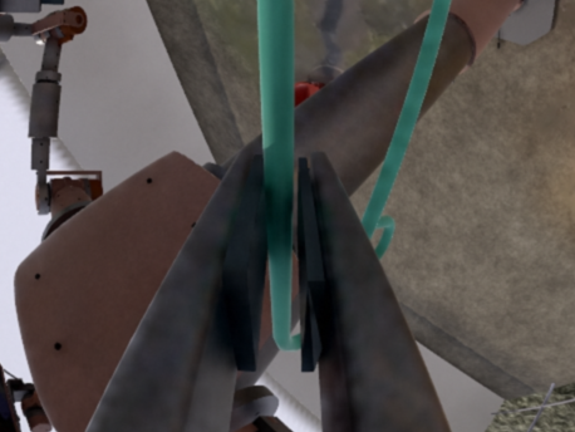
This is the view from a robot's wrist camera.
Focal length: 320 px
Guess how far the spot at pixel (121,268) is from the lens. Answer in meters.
Approximately 0.281 m.
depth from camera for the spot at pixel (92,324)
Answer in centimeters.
That's 24.5 cm.
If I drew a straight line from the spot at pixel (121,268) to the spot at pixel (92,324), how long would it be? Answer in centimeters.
Roughly 6.3 cm.
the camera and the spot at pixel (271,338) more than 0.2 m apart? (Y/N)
Y
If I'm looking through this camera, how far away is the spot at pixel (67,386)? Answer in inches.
8.3 in.
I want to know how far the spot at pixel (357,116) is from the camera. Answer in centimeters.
About 41.9 cm.
